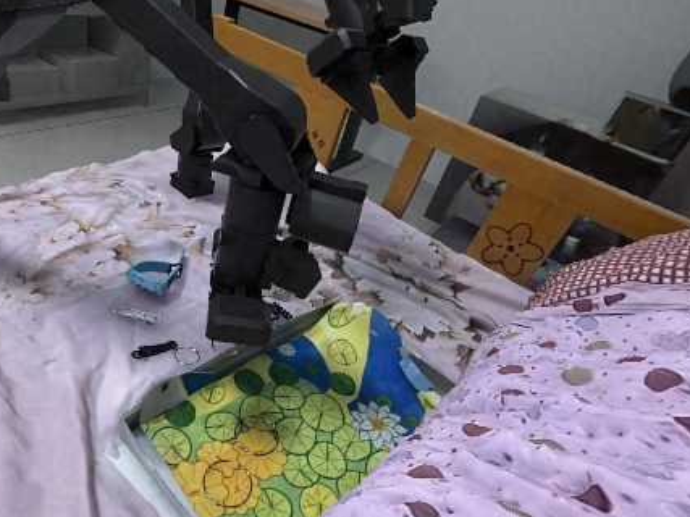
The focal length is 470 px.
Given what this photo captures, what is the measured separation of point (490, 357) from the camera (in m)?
0.519

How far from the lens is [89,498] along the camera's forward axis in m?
0.364

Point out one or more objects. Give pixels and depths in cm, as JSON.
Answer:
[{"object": "blue smart watch", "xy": [159, 267], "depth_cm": 64.4}]

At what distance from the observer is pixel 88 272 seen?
61.0 centimetres

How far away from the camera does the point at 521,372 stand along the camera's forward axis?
1.456 feet

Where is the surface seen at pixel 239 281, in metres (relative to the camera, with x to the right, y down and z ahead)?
(-0.110, 0.025, 0.468)

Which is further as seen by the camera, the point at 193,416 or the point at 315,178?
the point at 193,416

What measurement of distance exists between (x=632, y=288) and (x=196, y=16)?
2.287 ft

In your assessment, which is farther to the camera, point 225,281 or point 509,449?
point 225,281

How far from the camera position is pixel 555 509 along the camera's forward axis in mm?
274

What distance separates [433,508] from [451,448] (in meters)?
0.090

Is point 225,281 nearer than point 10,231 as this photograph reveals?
Yes

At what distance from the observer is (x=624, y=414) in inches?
13.62

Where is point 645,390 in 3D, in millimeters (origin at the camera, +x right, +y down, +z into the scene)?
(216, 100, 391)

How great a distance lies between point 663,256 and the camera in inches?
24.30

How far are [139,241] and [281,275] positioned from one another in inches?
13.93

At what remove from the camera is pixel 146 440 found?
446 millimetres

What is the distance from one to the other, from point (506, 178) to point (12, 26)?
0.773 meters
